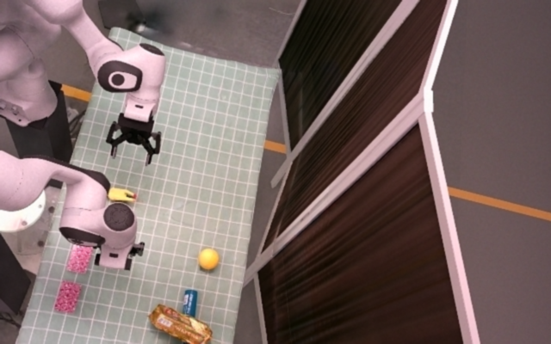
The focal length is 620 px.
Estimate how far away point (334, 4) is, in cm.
212.0
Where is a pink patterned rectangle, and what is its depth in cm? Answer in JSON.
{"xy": [77, 260], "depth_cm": 183.6}
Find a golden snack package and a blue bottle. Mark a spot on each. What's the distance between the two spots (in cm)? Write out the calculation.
Golden snack package: at (171, 325), depth: about 177.4 cm
Blue bottle: at (188, 295), depth: about 183.9 cm
Gap across the image: about 8.3 cm
Depth gap = 183.9 - 177.4 = 6.5 cm
Straight-line distance = sqrt(gap across the image^2 + depth gap^2) = sqrt(8.3^2 + 6.5^2) = 10.5 cm
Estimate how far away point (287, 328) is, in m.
2.041
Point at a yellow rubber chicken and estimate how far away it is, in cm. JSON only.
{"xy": [121, 193], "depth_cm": 191.1}
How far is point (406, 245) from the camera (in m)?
1.206
